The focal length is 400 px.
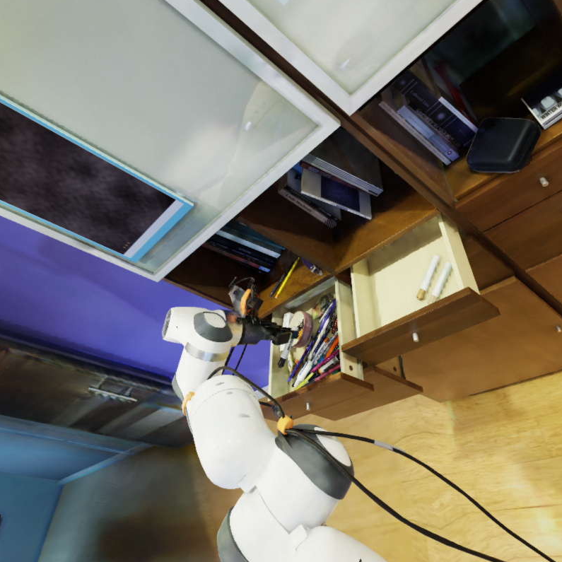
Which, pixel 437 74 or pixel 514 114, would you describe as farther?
pixel 437 74

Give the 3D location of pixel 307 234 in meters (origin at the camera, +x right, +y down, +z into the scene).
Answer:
(0.078, -0.138, 1.113)

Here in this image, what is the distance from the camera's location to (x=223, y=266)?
1.336m

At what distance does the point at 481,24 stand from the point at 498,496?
64.45 inches

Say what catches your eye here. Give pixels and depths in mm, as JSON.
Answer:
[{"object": "black case", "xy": [494, 149], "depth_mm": 785}]

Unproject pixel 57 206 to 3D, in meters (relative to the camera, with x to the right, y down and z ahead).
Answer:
(-0.499, -0.175, 0.924)

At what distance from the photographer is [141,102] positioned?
70.5 centimetres

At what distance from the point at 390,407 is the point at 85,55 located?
2001 millimetres

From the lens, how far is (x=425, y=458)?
1.888 m

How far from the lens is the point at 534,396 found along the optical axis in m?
1.615

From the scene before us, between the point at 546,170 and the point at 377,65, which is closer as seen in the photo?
the point at 377,65

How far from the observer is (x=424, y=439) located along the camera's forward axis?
1.924 metres

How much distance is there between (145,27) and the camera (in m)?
0.596

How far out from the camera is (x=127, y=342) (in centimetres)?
238.4

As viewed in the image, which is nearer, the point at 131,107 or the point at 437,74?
the point at 131,107

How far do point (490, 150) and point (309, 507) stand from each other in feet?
2.383

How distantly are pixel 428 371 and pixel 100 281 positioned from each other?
1.462 meters

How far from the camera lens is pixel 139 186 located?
0.862 meters
